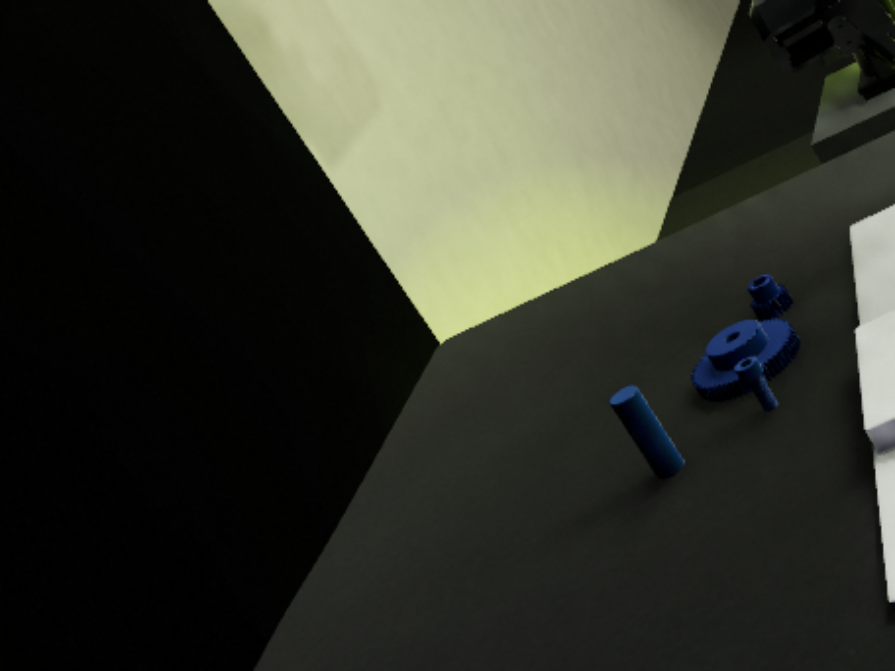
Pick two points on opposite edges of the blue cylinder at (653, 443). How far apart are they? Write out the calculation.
True span ≈ 5.1 cm
Endpoints: (620, 390), (673, 474)
Span in the image = √((673 - 620)² + (474 - 390)²) = 99 px
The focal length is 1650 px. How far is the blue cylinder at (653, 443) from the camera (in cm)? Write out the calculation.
Distance = focal length · true span / span in the image = 1650 · 5.1 / 99 = 85.0 cm
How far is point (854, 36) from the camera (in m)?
0.912
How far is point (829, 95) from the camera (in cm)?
124.4
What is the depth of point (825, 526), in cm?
71.8
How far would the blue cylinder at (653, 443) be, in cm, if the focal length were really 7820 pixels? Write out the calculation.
Distance = focal length · true span / span in the image = 7820 · 5.1 / 99 = 402.8 cm
